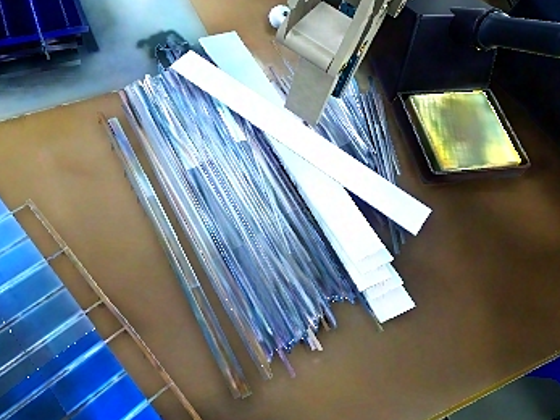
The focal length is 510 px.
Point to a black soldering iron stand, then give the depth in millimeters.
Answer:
(428, 46), 346 millimeters

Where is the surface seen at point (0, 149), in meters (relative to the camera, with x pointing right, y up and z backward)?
(-0.166, 0.036, -0.282)

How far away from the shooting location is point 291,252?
28.6cm

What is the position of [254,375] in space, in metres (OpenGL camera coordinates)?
(-0.014, -0.083, -0.255)

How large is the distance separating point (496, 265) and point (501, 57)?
16.0cm

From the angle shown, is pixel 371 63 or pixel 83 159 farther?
pixel 371 63

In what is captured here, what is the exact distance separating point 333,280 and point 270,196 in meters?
0.060

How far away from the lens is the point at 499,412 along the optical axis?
3.534 ft

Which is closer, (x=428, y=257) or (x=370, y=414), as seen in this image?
(x=370, y=414)

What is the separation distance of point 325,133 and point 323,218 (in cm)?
7.1

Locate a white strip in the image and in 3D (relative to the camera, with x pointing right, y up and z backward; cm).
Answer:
(378, 194), at (5.7, 0.9, -31.1)

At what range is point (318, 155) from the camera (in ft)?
1.033

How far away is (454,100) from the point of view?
36.4 centimetres

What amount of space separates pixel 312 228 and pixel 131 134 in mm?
125

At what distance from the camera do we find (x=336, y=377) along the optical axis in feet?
0.870

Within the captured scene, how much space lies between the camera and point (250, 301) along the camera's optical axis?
270mm

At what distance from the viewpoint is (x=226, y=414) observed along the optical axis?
0.798 feet

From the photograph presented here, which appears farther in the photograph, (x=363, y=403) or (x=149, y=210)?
(x=149, y=210)

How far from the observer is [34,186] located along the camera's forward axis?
10.87 inches
